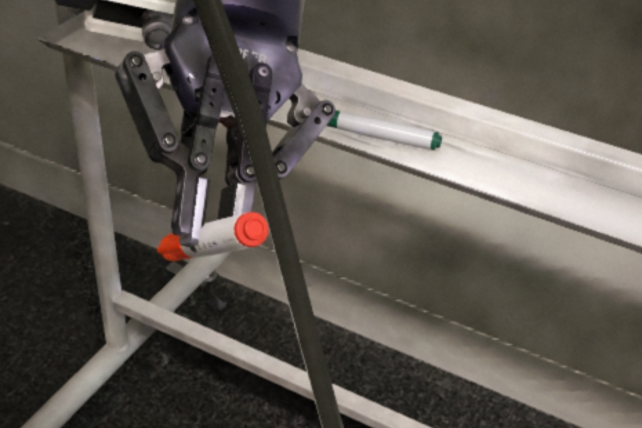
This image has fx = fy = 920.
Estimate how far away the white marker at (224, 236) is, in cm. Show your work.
Physical size ≈ 1.7 cm
Edges: (221, 219), (227, 252)
Apparent size = √((227 - 221)² + (252 - 219)²) = 34 px
Depth = focal length · physical size / apparent size = 920 · 1.7 / 34 = 46.0 cm
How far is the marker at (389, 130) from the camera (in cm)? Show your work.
Physical size ≈ 9.6 cm
Edges: (337, 119), (441, 142)
Apparent size = √((441 - 337)² + (142 - 119)²) = 107 px
Depth = focal length · physical size / apparent size = 920 · 9.6 / 107 = 82.5 cm
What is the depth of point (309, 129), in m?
0.54
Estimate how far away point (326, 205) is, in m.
1.40
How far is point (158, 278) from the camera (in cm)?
160.2
